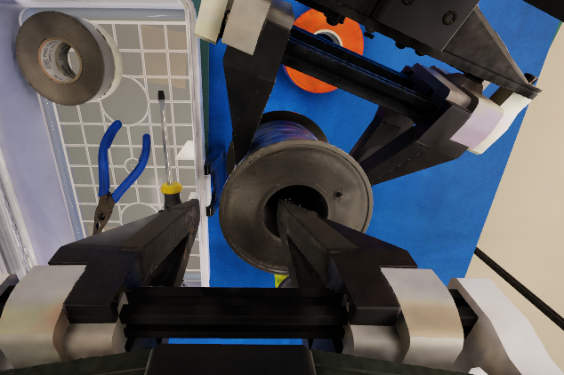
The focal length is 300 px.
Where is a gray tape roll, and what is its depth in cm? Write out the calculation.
Position in the image: (41, 69)
Endpoints: (33, 88), (94, 27)
Span in pixels = √((94 - 33)² + (88 - 27)²) = 86 px
Real span ≈ 7.7 cm
Distance = focal length · real span / span in pixels = 300 · 7.7 / 86 = 26.9 cm
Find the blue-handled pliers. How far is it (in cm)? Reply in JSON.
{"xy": [103, 188], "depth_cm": 33.4}
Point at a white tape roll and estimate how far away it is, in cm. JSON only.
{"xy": [114, 86], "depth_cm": 29.1}
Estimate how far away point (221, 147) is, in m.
0.319
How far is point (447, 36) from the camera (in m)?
0.104
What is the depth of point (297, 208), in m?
0.140
